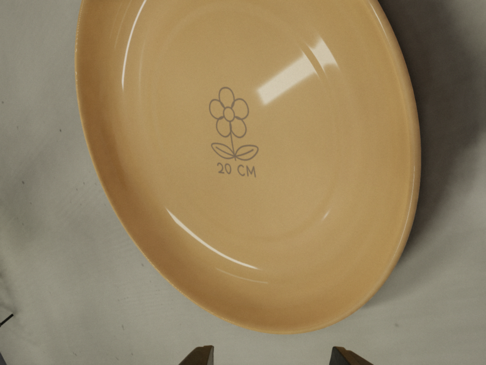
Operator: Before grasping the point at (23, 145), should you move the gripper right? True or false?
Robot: false
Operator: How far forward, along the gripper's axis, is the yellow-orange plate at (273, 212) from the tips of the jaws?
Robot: 10.2 centimetres or so.
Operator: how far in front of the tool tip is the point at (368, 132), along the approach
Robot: 8.0 centimetres forward.
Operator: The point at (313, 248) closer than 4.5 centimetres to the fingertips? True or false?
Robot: false
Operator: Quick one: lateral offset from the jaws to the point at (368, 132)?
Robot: Maybe 4.1 centimetres to the right.
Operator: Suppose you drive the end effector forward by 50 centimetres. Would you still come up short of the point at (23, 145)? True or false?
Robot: false
